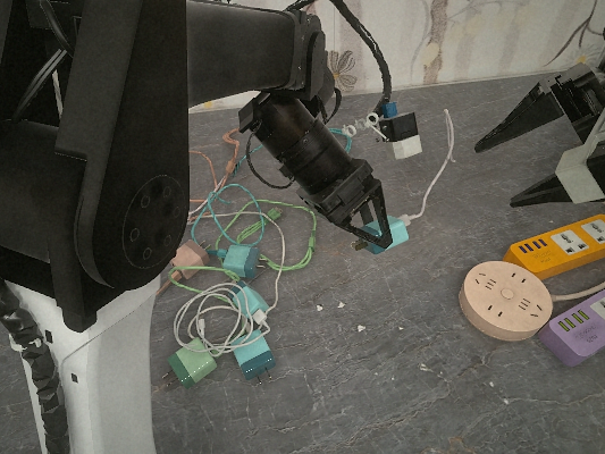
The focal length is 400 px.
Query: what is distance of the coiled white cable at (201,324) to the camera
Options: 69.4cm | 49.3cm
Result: 49.3cm
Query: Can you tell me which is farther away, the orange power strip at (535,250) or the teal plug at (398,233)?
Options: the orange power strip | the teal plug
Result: the orange power strip
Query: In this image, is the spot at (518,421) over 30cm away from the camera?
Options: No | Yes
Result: Yes
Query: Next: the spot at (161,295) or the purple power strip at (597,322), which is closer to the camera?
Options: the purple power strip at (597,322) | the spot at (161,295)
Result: the purple power strip at (597,322)
